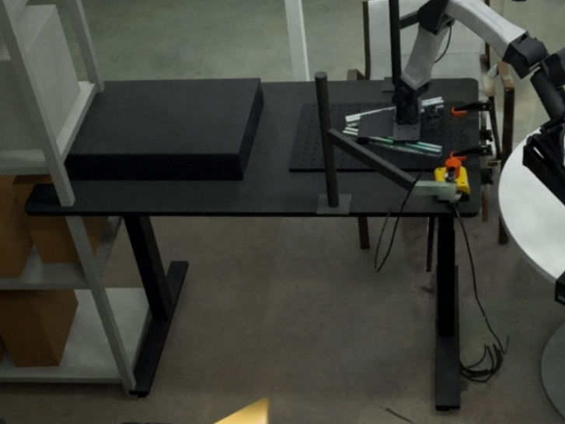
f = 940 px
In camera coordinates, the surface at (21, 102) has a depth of 2.39 m.
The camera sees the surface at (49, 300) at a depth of 2.97 m.
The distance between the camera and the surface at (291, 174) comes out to 2.48 m.
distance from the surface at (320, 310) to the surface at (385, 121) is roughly 0.90 m
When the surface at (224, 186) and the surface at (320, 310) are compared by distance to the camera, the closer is the surface at (224, 186).
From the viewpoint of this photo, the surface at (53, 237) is 2.71 m away.
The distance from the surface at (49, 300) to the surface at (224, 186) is 0.84 m.
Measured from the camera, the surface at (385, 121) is 2.55 m away.
